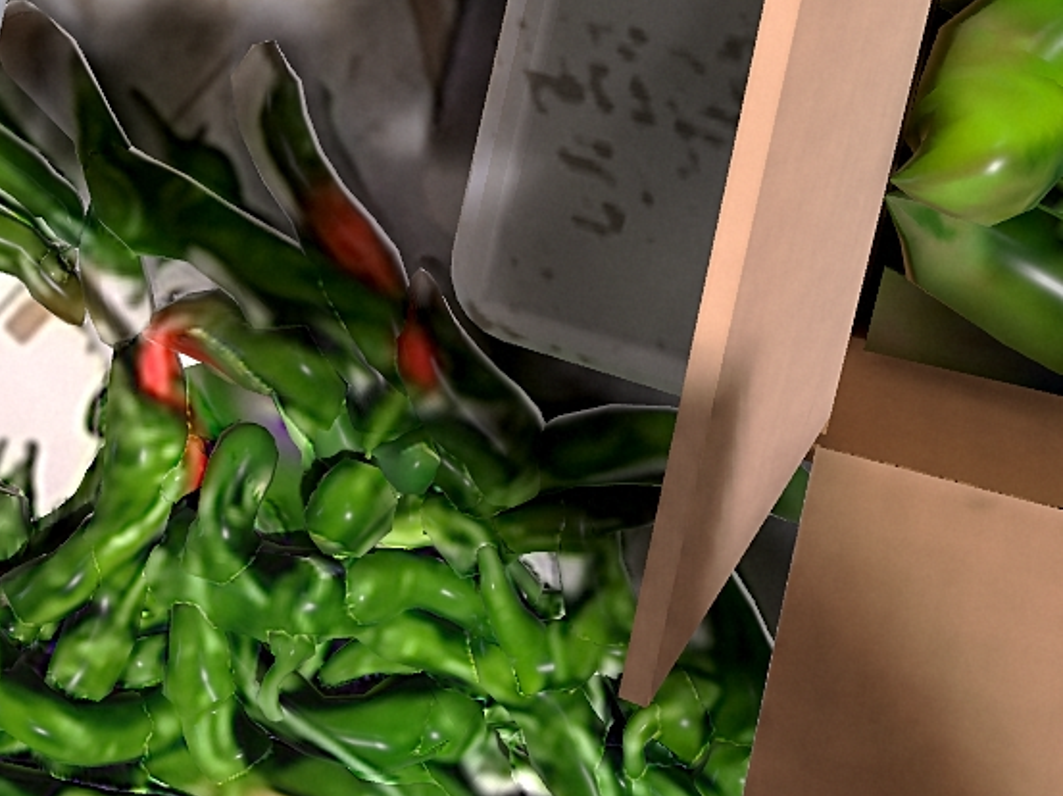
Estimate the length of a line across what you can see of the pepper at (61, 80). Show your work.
Actual size ≈ 2.4 cm
Opposite edges: (34, 102), (86, 61)
Apparent size = √((86 - 34)² + (102 - 61)²) = 66 px
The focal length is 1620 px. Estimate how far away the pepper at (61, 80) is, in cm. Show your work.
Depth = focal length × actual size / apparent size = 1620 × 2.4 / 66 = 58.9 cm
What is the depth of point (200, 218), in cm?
58.7
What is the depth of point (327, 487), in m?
0.563
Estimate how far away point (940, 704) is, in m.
0.200
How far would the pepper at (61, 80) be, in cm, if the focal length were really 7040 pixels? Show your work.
Depth = focal length × actual size / apparent size = 7040 × 2.4 / 66 = 256.0 cm
